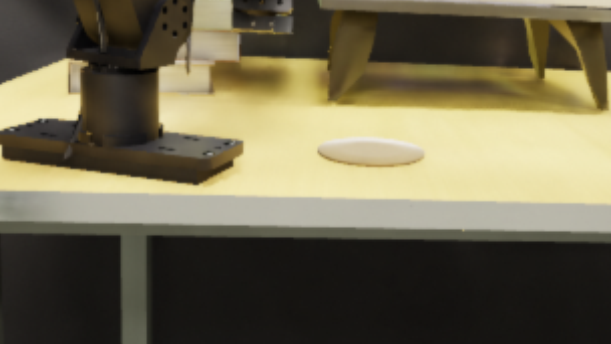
Q: Along the viewing direction, how far away is the point at (199, 202), in feet?
A: 2.1ft
Q: Along the viewing direction, how far away is the coaster located at (340, 151), in feet?
A: 2.5ft
Q: Along the viewing direction, how far away is the point at (471, 210), in feet?
A: 2.1ft
Q: Along the viewing direction, how far away is the point at (517, 59), in feet?
A: 4.7ft
Q: Along the viewing direction, how far away is the point at (47, 316), in feet?
A: 5.0ft
Q: Along the viewing direction, how far away is the point at (513, 278), in feet?
A: 5.2ft
Q: From where this photo was taken, how far away is the point at (302, 75), in feet?
A: 4.0ft
Q: Estimate the true distance between the point at (513, 278) and the coaster located at (340, 151). Answer in feet.
A: 3.1ft
